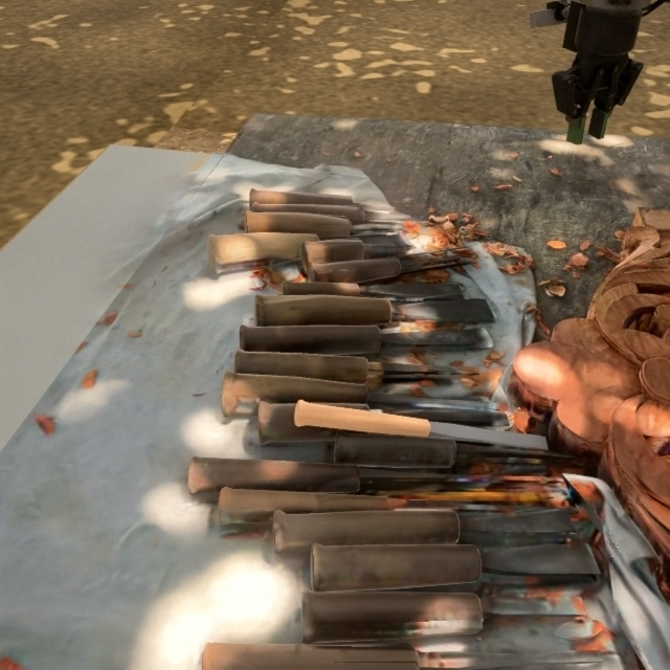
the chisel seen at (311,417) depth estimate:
59.3 cm
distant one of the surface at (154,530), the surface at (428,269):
The surface at (428,269)
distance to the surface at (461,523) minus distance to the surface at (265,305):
-18.0 cm
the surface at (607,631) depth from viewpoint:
50.4 cm
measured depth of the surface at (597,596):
52.6 cm
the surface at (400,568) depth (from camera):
51.0 cm
